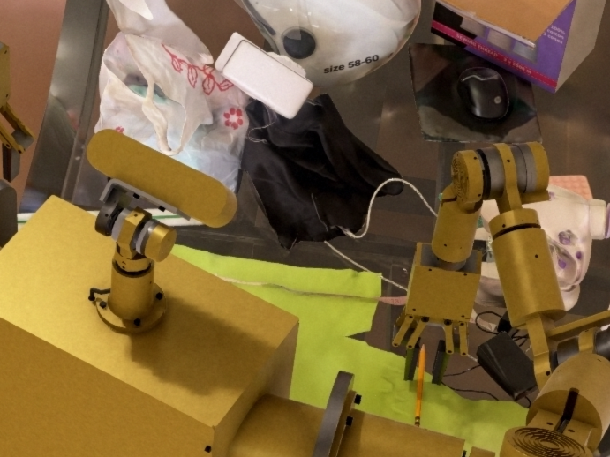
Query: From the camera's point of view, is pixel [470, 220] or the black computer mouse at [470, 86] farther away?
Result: the black computer mouse at [470, 86]
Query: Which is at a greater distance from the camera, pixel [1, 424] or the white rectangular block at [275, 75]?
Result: the white rectangular block at [275, 75]
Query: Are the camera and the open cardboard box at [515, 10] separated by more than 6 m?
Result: no
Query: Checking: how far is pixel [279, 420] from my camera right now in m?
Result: 2.4 m
